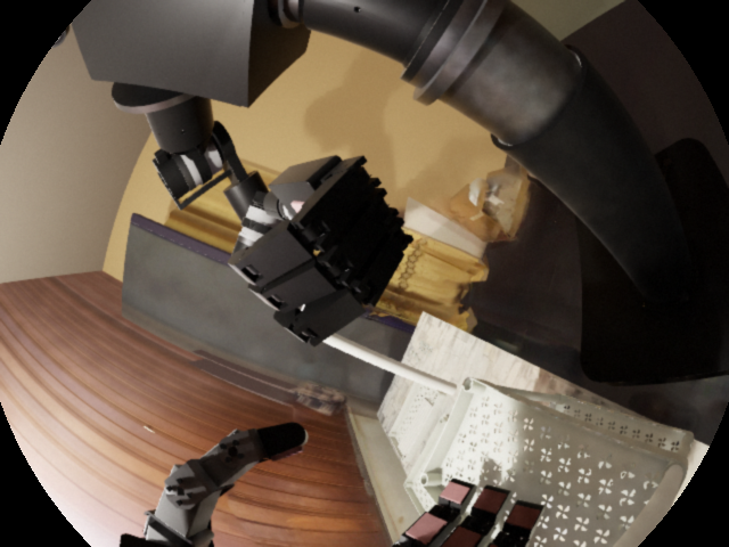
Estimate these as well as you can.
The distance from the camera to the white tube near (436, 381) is 26.2 centimeters.
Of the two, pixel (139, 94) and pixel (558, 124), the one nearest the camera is pixel (558, 124).
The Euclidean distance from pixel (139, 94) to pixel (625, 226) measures 71.4 centimeters.
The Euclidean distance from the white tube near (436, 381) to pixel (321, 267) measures 17.5 centimeters.
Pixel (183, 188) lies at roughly 48.6 centimeters from the camera.
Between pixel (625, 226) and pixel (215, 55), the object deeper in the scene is pixel (625, 226).
